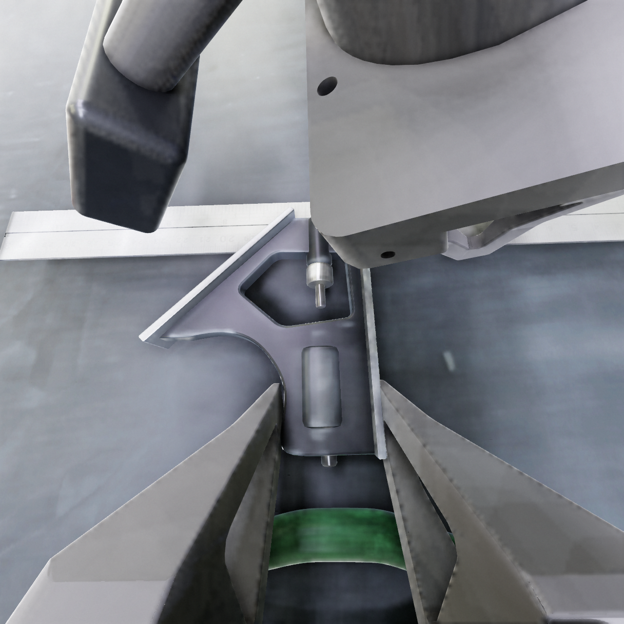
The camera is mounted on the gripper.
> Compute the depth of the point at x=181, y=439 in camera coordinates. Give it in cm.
The depth is 12.1 cm.
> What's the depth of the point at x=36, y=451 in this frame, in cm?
12.1 cm from the camera.
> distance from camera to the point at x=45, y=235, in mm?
Close to 129 mm.
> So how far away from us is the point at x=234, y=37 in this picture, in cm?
Roughly 19.7 cm.
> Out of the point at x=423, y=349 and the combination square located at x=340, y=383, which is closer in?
The combination square located at x=340, y=383 is nearer.
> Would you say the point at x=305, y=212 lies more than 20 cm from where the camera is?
No.
